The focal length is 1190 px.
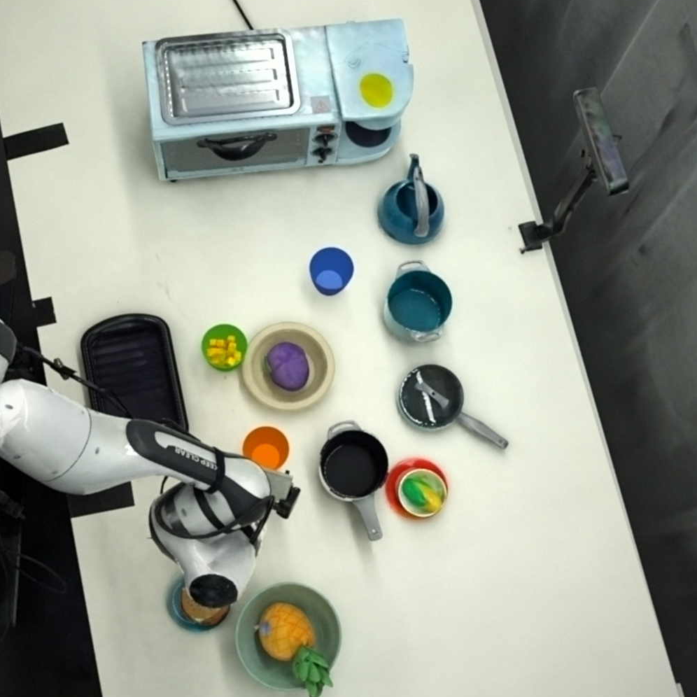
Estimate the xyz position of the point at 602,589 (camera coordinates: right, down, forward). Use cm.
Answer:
(43.0, 40.8, 201.8)

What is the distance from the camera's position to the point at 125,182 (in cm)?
215.0

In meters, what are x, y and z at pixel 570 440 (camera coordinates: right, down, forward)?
(0.389, 0.161, 2.084)

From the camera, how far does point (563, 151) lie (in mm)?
2545

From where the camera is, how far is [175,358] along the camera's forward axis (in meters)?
2.070

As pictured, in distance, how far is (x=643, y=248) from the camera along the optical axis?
7.066 ft

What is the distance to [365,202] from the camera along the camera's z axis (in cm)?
217.5

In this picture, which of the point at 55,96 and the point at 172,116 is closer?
the point at 172,116

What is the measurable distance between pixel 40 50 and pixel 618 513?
4.405ft

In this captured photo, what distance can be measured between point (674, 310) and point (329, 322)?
24.07 inches

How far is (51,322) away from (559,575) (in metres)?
0.976

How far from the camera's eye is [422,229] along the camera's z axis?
6.820ft

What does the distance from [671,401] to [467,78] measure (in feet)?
2.347

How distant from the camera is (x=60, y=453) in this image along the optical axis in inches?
57.37

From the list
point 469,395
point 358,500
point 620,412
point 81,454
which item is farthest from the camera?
point 620,412

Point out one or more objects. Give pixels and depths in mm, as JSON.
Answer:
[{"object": "black saucepan", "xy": [350, 451], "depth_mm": 2046}, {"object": "teal pot", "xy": [420, 306], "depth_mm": 2127}, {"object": "teal kettle", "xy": [412, 206], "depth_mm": 2177}, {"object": "orange pineapple plush", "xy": [276, 624], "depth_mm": 1876}, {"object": "light blue toaster oven", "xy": [357, 108], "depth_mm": 1994}]

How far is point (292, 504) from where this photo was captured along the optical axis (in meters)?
1.867

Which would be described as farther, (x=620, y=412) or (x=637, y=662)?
(x=620, y=412)
